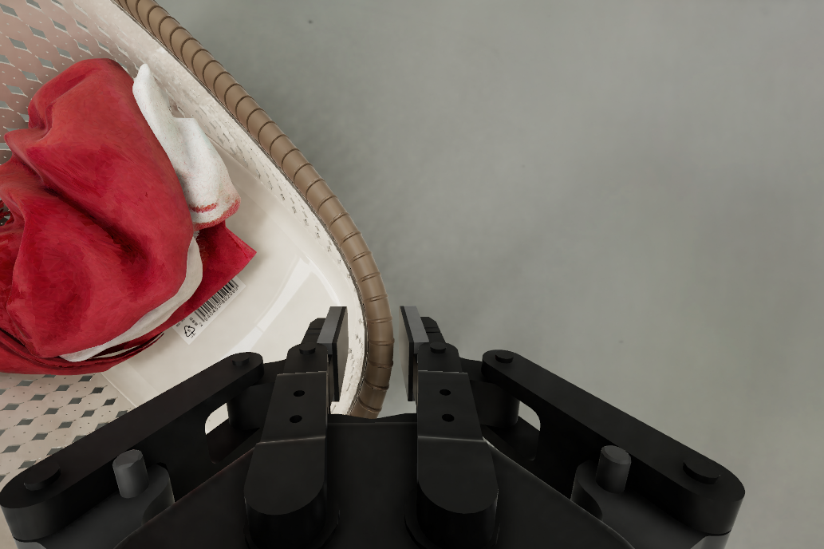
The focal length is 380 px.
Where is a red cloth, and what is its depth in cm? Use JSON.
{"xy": [74, 176], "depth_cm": 18.9}
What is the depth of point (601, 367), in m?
0.274
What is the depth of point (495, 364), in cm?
10.6
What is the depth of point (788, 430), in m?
0.266
